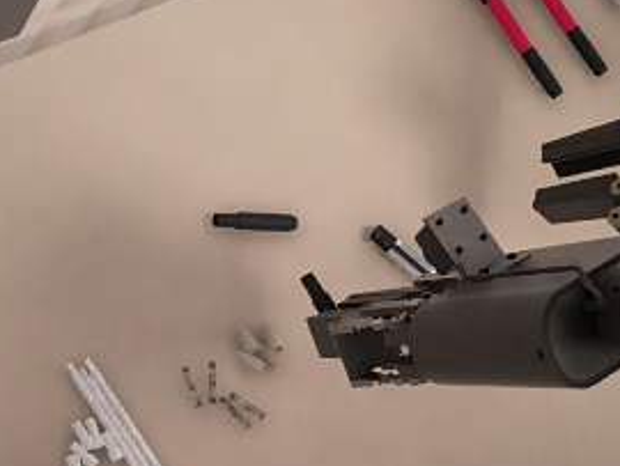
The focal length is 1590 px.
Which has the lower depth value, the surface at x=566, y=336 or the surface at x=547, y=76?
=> The surface at x=566, y=336
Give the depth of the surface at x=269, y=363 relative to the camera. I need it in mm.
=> Roughly 888mm
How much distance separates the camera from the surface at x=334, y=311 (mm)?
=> Roughly 836mm
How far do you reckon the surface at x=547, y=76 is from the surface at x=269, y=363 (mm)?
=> Roughly 296mm
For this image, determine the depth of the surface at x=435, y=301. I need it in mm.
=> Roughly 723mm
